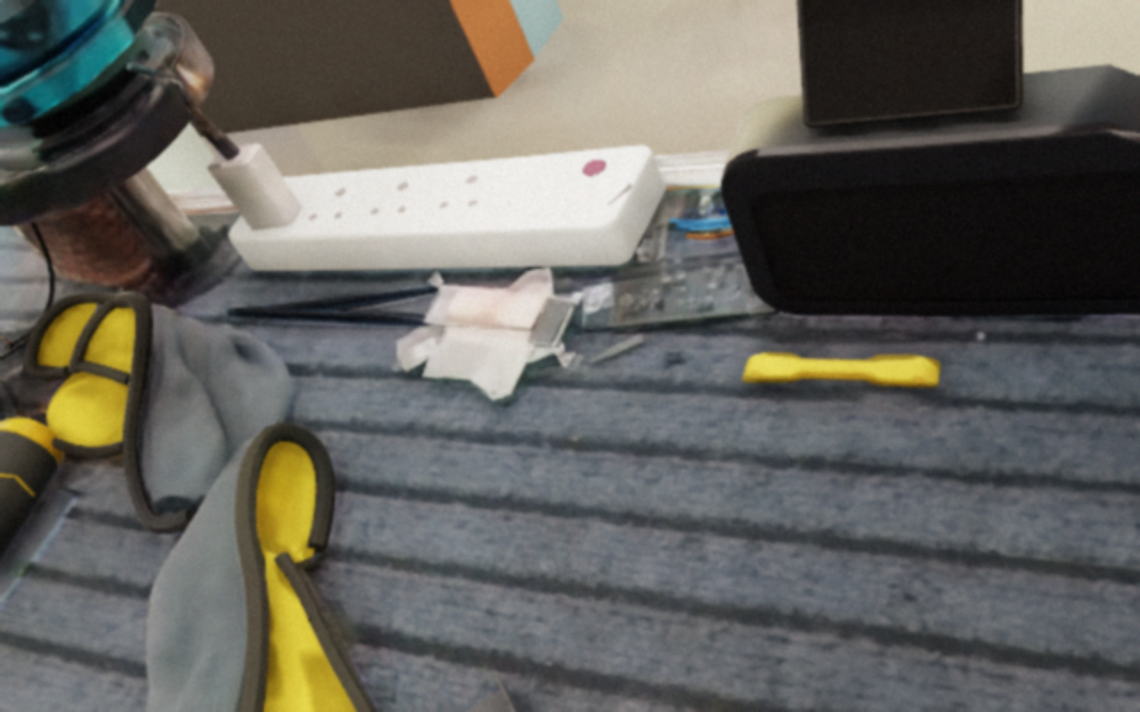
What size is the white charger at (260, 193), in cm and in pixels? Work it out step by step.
Real size ≈ 4.9 cm
Edges: (235, 158), (284, 225)
Size in pixels = √((284 - 235)² + (225 - 158)²) = 83 px
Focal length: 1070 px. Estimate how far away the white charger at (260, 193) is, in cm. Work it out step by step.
Depth = focal length · real size / size in pixels = 1070 · 4.9 / 83 = 63.2 cm
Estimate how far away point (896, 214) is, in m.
0.419
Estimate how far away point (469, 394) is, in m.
0.525
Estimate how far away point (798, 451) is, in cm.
43.4
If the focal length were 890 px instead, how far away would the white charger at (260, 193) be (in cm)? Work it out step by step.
Depth = focal length · real size / size in pixels = 890 · 4.9 / 83 = 52.5 cm
